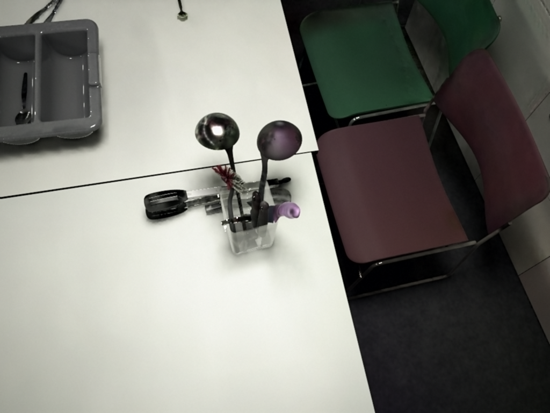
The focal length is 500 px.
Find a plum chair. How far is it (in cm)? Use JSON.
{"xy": [395, 170], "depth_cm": 158.1}
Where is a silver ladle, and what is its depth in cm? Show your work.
Pixel: (217, 130)
Endpoints: (214, 149), (236, 123)
Apparent size = sqrt((236 - 214)**2 + (149 - 123)**2) = 34 px
Actual size ~ 7.0 cm
Distance from the camera = focal length * actual size / apparent size = 500 * 7.0 / 34 = 102.9 cm
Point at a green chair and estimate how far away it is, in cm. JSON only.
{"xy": [349, 47], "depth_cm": 175.3}
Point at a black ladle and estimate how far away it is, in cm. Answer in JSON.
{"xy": [275, 138], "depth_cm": 96.9}
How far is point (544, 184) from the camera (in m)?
1.229
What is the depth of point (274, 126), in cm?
98.0
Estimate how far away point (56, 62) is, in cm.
129.0
